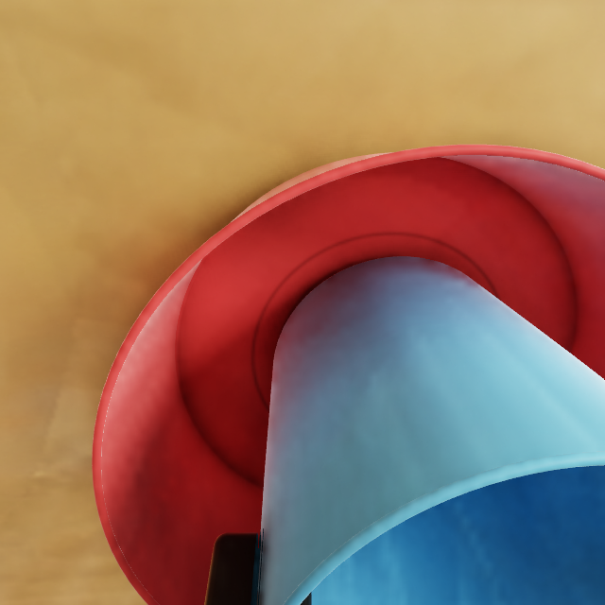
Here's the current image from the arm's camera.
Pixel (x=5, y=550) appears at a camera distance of 0.18 meters.
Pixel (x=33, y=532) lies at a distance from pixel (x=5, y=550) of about 0.01 meters.
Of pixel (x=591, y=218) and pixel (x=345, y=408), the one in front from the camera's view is pixel (x=345, y=408).
